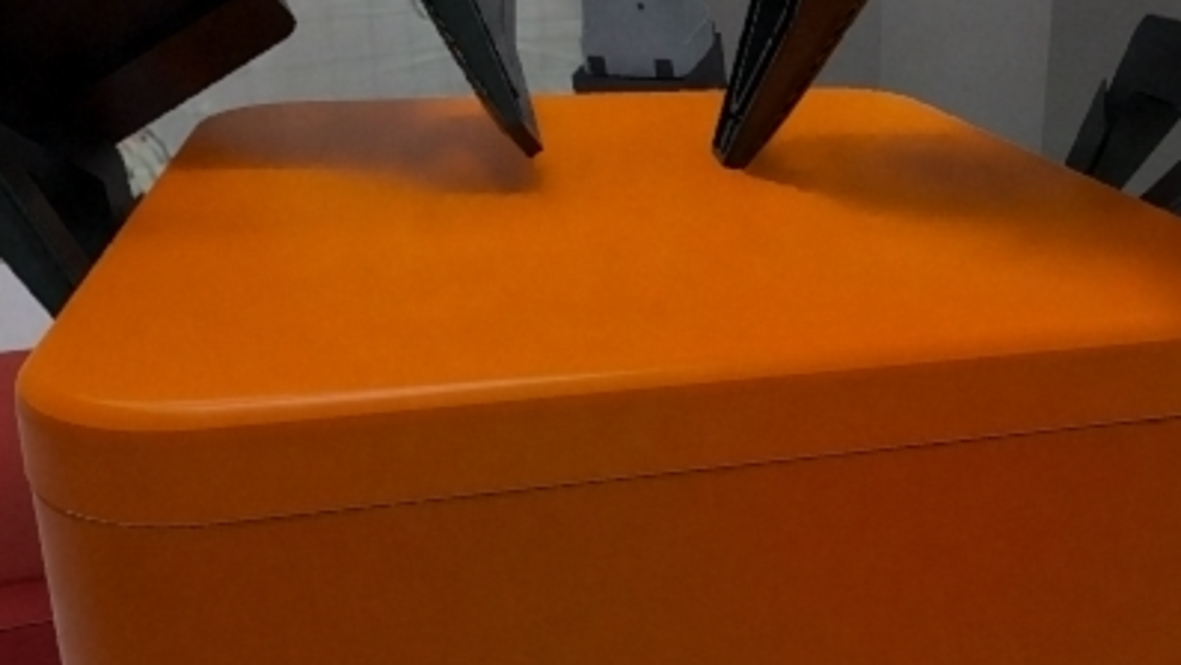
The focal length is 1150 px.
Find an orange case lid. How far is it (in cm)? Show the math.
Location: (663, 286)
Edge pixels: (42, 335), (1165, 210)
Apparent span = √((1165 - 42)² + (335 - 210)²) = 1130 px
Actual span ≈ 17.7 cm
Distance = focal length · actual span / apparent span = 1150 · 17.7 / 1130 = 18.0 cm
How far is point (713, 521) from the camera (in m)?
0.143
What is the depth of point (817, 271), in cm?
17.2
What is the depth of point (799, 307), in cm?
15.8
